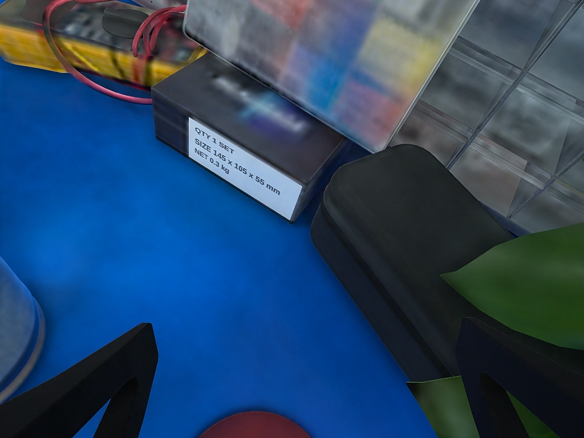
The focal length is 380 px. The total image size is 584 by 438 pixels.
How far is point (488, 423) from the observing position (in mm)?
94

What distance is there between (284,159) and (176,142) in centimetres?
9.9

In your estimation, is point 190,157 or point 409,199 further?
point 190,157

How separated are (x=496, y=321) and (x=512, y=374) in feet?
0.455

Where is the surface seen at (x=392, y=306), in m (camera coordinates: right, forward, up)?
(0.061, 0.232, -0.053)

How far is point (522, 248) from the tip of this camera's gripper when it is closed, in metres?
0.111

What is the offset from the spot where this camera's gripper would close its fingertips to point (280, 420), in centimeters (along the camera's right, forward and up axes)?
(-1.0, 10.7, -8.1)

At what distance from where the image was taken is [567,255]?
15.4 cm

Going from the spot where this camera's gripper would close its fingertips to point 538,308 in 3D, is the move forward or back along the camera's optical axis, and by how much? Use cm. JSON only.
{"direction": "forward", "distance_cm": 4.6}

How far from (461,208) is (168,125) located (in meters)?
0.222

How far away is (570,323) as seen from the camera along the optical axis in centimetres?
14.9

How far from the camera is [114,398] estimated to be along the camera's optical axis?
0.100 m

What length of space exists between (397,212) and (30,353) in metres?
0.219

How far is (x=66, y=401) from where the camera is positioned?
7.2 cm

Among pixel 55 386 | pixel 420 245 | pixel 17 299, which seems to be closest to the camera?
pixel 55 386

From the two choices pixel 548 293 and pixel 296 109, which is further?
pixel 296 109

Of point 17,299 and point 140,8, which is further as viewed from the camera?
point 140,8

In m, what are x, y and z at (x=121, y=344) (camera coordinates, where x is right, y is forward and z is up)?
(-0.042, 0.095, -0.031)

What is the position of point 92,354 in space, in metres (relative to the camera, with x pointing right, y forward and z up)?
(-0.046, 0.089, -0.032)

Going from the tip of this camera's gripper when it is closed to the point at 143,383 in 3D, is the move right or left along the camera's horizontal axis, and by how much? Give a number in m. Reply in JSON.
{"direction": "left", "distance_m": 0.044}

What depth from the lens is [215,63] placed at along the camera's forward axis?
312 millimetres

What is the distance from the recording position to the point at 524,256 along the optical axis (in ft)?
0.542

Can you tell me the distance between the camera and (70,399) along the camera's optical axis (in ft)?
0.241

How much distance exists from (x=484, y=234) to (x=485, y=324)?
15.8cm

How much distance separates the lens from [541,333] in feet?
0.498

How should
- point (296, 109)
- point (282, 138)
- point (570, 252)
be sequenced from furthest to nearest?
point (296, 109) > point (282, 138) > point (570, 252)
